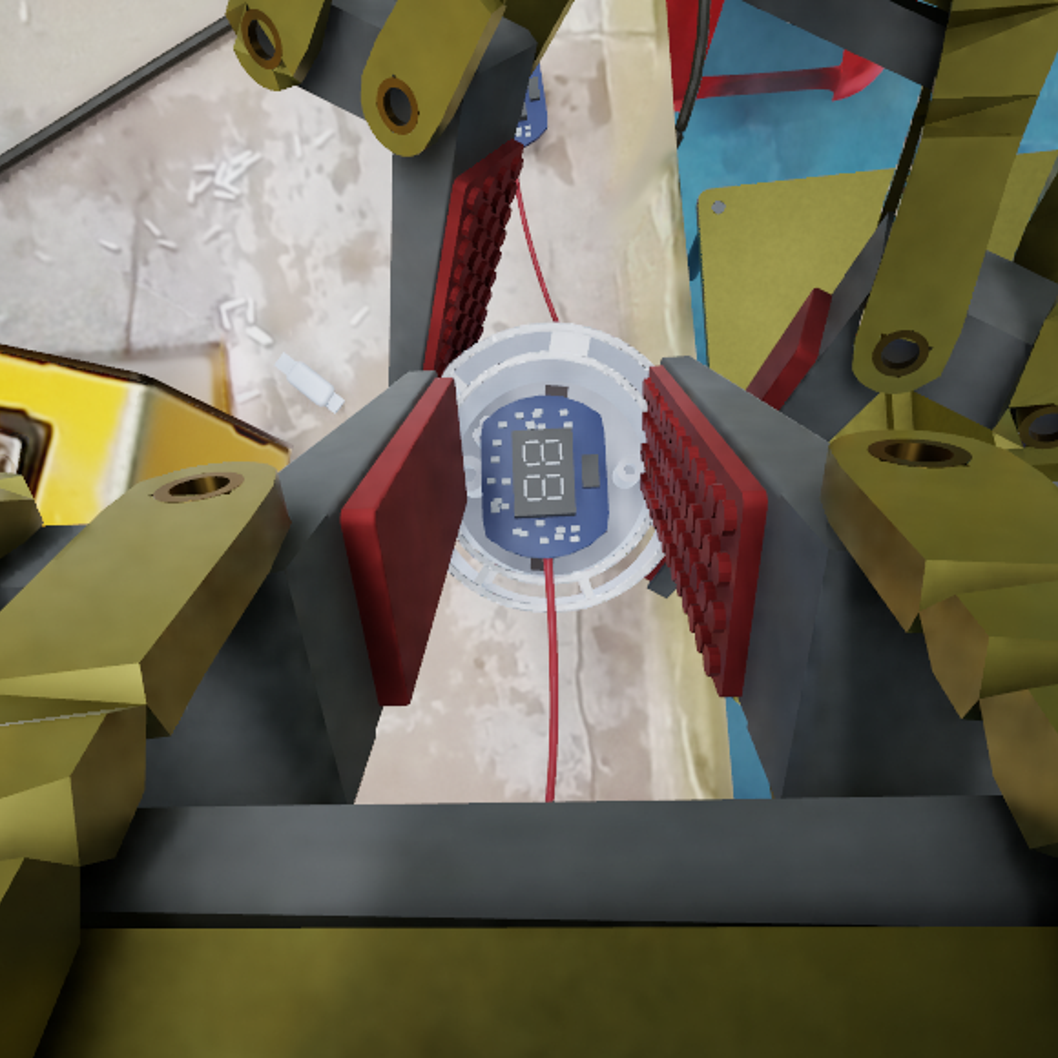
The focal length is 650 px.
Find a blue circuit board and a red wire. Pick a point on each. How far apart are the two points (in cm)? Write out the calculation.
Blue circuit board: at (535, 447), depth ≈ 11.7 cm
Red wire: at (549, 628), depth ≈ 11.7 cm
Difference across the image ≈ 3.3 cm
Depth difference = 11.7 - 11.7 = 0.0 cm
Straight-line distance = √(difference across the image² + depth difference²) = √(3.3² + 0.0²) = 3.3 cm
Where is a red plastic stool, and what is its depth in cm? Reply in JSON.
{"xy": [861, 70], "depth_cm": 84.1}
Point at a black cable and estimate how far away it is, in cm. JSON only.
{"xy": [84, 112], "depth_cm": 19.8}
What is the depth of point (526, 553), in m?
0.117
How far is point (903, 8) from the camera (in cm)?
6.2
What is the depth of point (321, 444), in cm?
7.0
